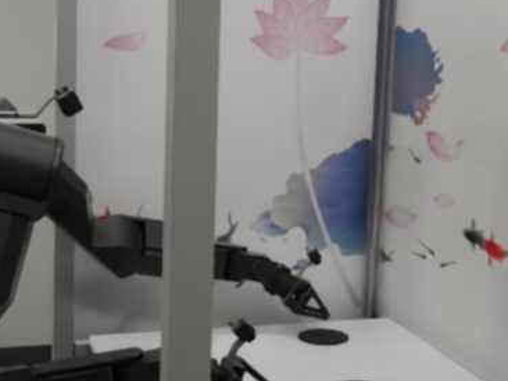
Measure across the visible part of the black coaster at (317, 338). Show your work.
Physical size ≈ 11.3 cm
Edges: (297, 336), (348, 336)
Apparent size = 348 - 297 = 51 px
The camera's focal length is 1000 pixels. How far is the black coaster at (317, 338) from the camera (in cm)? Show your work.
Depth = focal length * physical size / apparent size = 1000 * 11.3 / 51 = 221.6 cm
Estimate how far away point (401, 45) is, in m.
2.301
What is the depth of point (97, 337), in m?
2.135
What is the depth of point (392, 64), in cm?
233.6
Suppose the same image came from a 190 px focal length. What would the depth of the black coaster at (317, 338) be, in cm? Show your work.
Depth = focal length * physical size / apparent size = 190 * 11.3 / 51 = 42.1 cm
